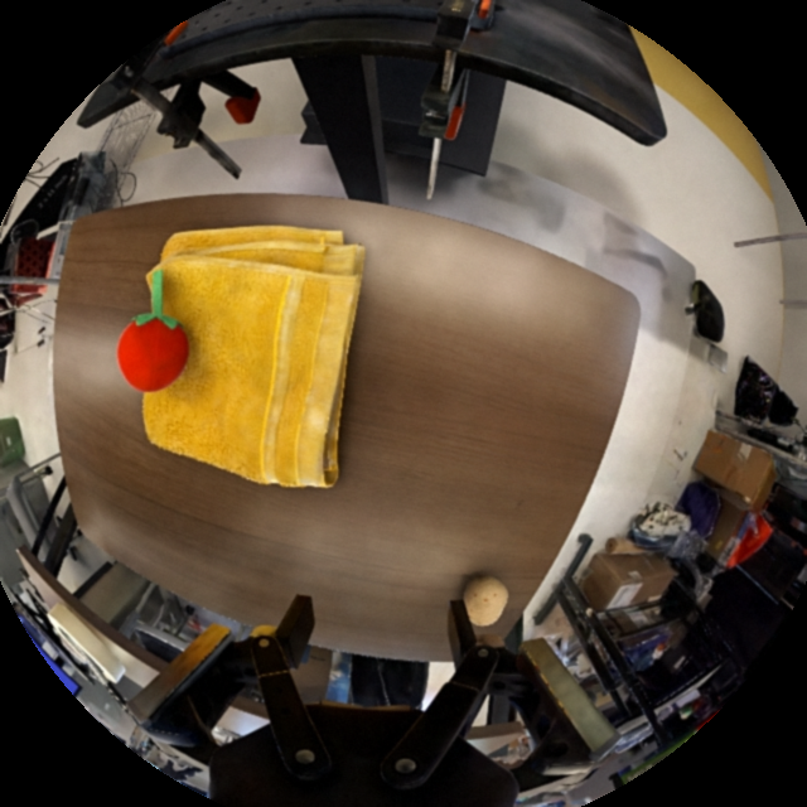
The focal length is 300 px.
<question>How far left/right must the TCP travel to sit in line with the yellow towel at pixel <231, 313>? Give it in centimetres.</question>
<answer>10.2 cm left.</answer>
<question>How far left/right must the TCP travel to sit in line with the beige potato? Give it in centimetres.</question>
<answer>8.1 cm right.</answer>
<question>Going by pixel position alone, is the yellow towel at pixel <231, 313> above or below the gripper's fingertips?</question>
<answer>Above.</answer>
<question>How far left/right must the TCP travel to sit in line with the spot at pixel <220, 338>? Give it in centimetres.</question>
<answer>11.2 cm left.</answer>
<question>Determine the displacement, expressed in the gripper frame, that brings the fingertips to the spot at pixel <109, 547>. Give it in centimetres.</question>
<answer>40.4 cm left, 9.5 cm down, 11.5 cm forward.</answer>
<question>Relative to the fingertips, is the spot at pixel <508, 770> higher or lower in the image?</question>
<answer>Lower.</answer>
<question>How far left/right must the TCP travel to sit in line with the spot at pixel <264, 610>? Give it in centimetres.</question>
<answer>14.3 cm left.</answer>
